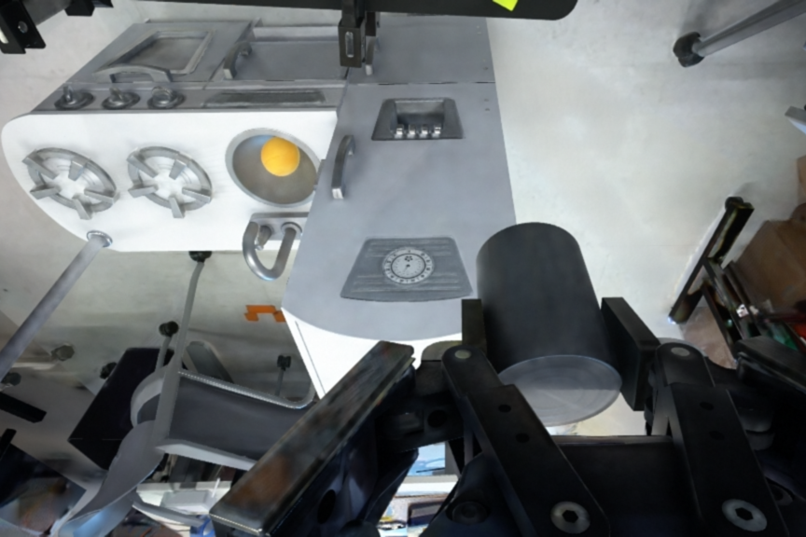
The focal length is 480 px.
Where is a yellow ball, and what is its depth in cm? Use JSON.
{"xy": [281, 152], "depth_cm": 82.0}
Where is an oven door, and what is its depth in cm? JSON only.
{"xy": [167, 49], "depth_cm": 94.4}
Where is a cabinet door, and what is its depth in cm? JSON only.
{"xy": [274, 59], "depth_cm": 89.4}
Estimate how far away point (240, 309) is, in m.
1.826
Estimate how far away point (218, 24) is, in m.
1.012
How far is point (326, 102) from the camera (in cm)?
77.7
